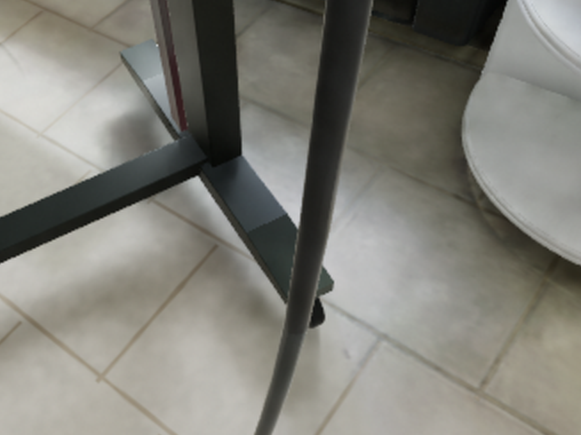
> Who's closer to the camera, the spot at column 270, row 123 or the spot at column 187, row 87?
spot at column 187, row 87
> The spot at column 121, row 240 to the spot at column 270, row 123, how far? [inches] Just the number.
15.0
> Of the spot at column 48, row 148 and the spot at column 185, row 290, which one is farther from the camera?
spot at column 48, row 148
